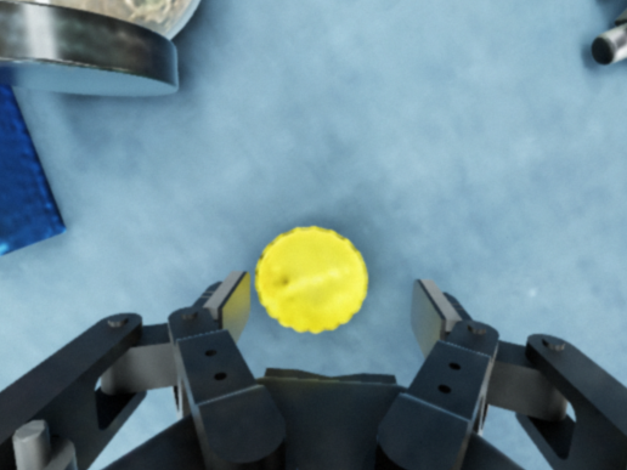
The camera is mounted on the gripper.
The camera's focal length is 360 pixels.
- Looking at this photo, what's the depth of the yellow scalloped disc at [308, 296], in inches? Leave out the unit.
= 6.8
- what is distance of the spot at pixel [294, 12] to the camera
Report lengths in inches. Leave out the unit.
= 5.6
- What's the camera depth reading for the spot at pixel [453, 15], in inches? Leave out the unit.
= 5.5
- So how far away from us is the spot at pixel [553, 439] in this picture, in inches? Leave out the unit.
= 3.7
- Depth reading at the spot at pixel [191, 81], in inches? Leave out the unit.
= 6.0
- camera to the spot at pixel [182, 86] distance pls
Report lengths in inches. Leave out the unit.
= 6.0
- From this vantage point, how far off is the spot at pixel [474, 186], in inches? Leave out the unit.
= 6.3
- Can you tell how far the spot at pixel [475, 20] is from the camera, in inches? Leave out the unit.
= 5.5
